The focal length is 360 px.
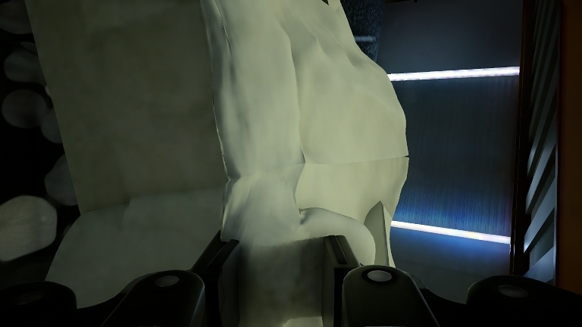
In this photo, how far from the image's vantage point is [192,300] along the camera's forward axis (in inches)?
2.14

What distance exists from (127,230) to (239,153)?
130mm

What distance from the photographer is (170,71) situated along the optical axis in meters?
0.189

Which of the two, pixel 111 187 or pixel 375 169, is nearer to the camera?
pixel 375 169

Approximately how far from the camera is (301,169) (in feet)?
0.319

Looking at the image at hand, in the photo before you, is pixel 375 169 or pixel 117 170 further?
pixel 117 170

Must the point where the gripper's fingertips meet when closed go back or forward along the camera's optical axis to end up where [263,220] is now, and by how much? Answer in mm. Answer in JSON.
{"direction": "back", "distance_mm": 17}

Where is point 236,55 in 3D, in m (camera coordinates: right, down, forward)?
(-0.015, -0.029, 0.097)

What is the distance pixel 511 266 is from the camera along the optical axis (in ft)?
4.298

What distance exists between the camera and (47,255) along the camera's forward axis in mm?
512

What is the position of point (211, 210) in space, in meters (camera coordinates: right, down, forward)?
(-0.038, 0.022, 0.174)

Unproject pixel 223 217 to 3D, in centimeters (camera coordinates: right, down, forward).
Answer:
(-1.7, 1.3, 9.0)

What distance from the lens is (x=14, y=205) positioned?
483 mm

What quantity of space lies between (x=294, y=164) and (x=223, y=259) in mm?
33

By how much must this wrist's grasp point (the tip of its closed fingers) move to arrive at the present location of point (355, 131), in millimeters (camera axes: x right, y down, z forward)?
(25, -40, 21)

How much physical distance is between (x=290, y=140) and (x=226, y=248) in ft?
0.114

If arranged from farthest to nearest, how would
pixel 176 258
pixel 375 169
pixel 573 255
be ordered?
pixel 573 255, pixel 176 258, pixel 375 169

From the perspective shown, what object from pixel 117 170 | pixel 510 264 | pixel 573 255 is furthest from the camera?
pixel 510 264

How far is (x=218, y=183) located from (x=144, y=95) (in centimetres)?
6.4

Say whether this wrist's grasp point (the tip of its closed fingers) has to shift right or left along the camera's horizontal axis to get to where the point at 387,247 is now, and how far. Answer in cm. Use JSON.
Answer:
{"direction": "right", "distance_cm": 4.0}

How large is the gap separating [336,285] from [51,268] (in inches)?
8.75

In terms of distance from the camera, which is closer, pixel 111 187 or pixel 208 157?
pixel 208 157

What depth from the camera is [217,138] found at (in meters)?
0.179

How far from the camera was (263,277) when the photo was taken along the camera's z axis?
87 millimetres

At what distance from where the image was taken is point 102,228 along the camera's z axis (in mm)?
213

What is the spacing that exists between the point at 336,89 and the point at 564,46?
23.08 inches

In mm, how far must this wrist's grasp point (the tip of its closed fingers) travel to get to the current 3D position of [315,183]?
25
